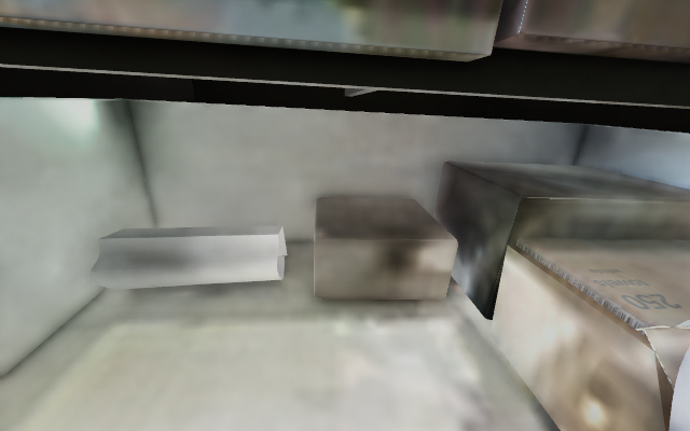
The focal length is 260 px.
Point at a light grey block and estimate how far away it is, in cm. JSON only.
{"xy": [161, 252], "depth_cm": 26.7}
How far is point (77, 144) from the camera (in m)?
0.259
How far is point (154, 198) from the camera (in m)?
0.372
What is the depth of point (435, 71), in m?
0.130
